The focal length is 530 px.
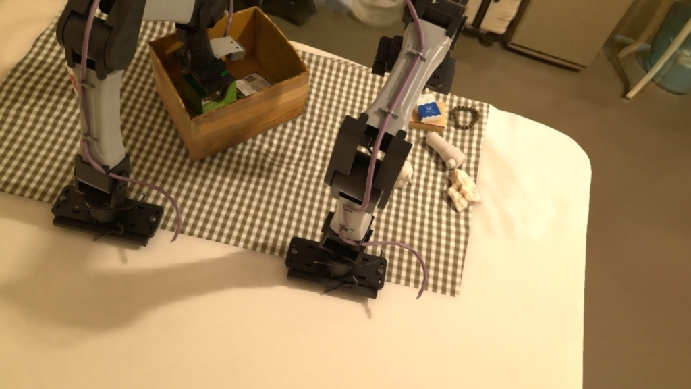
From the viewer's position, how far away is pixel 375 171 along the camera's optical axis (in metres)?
0.698

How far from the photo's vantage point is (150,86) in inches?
49.75

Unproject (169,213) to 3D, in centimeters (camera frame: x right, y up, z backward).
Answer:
(-36.5, -3.8, -109.1)

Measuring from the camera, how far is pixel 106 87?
2.686 feet

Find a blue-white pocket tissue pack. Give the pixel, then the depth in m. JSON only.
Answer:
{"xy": [427, 105], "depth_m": 1.302}

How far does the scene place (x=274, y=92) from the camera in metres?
1.138

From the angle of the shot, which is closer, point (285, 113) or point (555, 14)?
point (285, 113)

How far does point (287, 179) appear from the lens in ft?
3.859

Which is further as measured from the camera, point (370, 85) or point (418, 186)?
point (370, 85)

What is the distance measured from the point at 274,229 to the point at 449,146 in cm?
46.8

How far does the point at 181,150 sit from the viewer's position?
1.183 metres

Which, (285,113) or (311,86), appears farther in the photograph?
(311,86)

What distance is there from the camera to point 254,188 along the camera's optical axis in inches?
45.50

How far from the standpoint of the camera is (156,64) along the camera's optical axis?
1126mm

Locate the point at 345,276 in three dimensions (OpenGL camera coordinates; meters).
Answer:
(0.001, -0.161, -1.035)

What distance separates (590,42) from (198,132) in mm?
2096

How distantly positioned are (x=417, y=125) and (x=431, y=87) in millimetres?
395

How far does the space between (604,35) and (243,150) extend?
6.522ft
